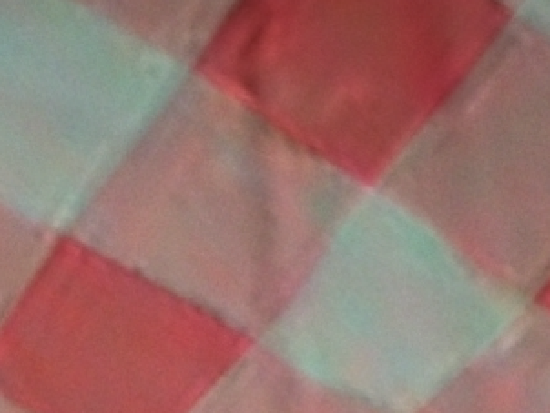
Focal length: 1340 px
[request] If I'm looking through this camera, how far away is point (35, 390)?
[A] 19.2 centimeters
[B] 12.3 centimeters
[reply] [A]
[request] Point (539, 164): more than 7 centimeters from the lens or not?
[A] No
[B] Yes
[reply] [B]
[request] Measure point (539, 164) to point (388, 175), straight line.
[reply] 2.0 centimeters
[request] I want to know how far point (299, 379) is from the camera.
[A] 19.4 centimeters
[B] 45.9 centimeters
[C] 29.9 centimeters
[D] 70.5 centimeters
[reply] [A]
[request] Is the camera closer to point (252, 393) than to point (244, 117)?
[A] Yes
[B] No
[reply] [B]
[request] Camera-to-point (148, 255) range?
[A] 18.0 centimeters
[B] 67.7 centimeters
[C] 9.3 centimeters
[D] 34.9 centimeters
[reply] [A]
